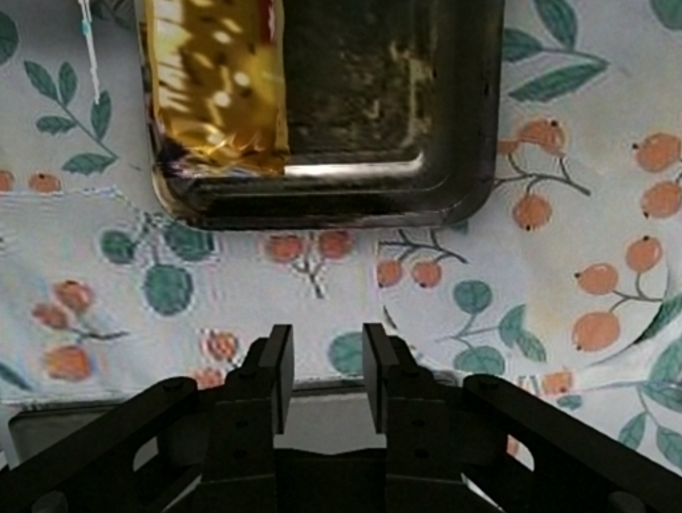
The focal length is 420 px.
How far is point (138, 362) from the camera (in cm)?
28.4
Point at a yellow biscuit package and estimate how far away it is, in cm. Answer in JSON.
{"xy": [216, 59], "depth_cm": 18.3}
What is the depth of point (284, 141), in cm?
22.4
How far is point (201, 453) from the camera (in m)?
0.107
